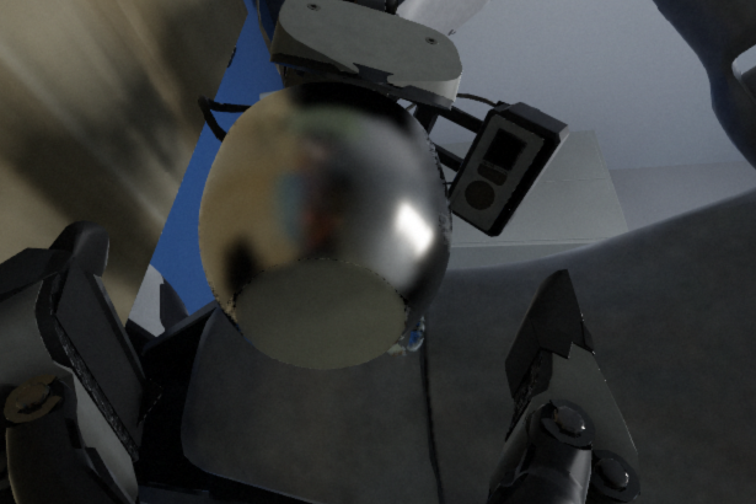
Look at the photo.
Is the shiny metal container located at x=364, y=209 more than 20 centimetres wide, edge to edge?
no
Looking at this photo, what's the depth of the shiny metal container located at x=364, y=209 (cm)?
About 10.0 centimetres from the camera.
